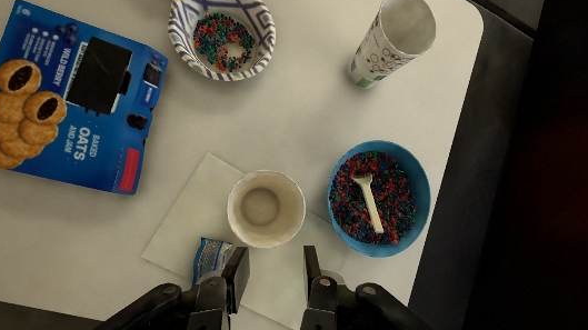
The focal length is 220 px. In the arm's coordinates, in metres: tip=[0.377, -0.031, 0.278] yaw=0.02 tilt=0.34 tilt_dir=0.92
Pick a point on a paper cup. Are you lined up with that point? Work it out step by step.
Paper cup: pixel (260, 200)
Where the gripper would land: (258, 225)
Error right in the picture ~ 0.004 m
Error up in the picture ~ 0.039 m
Picture right, in the arm's axes = (cos(yaw), sin(yaw)) = (cos(0.02), sin(0.02)) = (1.000, 0.020)
Picture up, in the arm's axes = (-sin(yaw), cos(yaw)) = (-0.020, 1.000)
Move = error right * picture right + error up * picture up = 0.004 * (1.000, 0.020) + 0.039 * (-0.020, 1.000) = (0.003, 0.039) m
Goal = tip + move = (0.377, -0.031) + (0.003, 0.039) = (0.380, 0.008) m
Length of the move = sqrt(0.003**2 + 0.039**2) = 0.039 m
Lined up (within 0.02 m)? 0.039 >= 0.02, so no
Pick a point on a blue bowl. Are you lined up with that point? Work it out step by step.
Blue bowl: pixel (391, 149)
Where the gripper would land: (258, 225)
Error right in the picture ~ 0.204 m
Error up in the picture ~ 0.119 m
Picture right, in the arm's axes = (cos(yaw), sin(yaw)) = (cos(0.02), sin(0.02)) = (1.000, 0.020)
Picture up, in the arm's axes = (-sin(yaw), cos(yaw)) = (-0.020, 1.000)
Move = error right * picture right + error up * picture up = 0.204 * (1.000, 0.020) + 0.119 * (-0.020, 1.000) = (0.202, 0.123) m
Goal = tip + move = (0.377, -0.031) + (0.202, 0.123) = (0.579, 0.092) m
Length of the move = sqrt(0.202**2 + 0.123**2) = 0.237 m
Lined up (within 0.02 m)? 0.237 >= 0.02, so no
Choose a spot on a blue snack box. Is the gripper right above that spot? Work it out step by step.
Blue snack box: pixel (81, 121)
Where the gripper would land: (258, 225)
Error right in the picture ~ -0.216 m
Error up in the picture ~ 0.135 m
Picture right, in the arm's axes = (cos(yaw), sin(yaw)) = (cos(0.02), sin(0.02)) = (1.000, 0.020)
Picture up, in the arm's axes = (-sin(yaw), cos(yaw)) = (-0.020, 1.000)
Move = error right * picture right + error up * picture up = -0.216 * (1.000, 0.020) + 0.135 * (-0.020, 1.000) = (-0.219, 0.131) m
Goal = tip + move = (0.377, -0.031) + (-0.219, 0.131) = (0.158, 0.100) m
Length of the move = sqrt((-0.219)**2 + 0.131**2) = 0.255 m
Lined up (within 0.02 m)? 0.255 >= 0.02, so no
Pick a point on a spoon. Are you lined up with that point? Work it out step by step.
Spoon: pixel (365, 183)
Where the gripper would land: (258, 225)
Error right in the picture ~ 0.159 m
Error up in the picture ~ 0.064 m
Picture right, in the arm's axes = (cos(yaw), sin(yaw)) = (cos(0.02), sin(0.02)) = (1.000, 0.020)
Picture up, in the arm's axes = (-sin(yaw), cos(yaw)) = (-0.020, 1.000)
Move = error right * picture right + error up * picture up = 0.159 * (1.000, 0.020) + 0.064 * (-0.020, 1.000) = (0.158, 0.067) m
Goal = tip + move = (0.377, -0.031) + (0.158, 0.067) = (0.535, 0.036) m
Length of the move = sqrt(0.158**2 + 0.067**2) = 0.172 m
Lined up (within 0.02 m)? 0.172 >= 0.02, so no
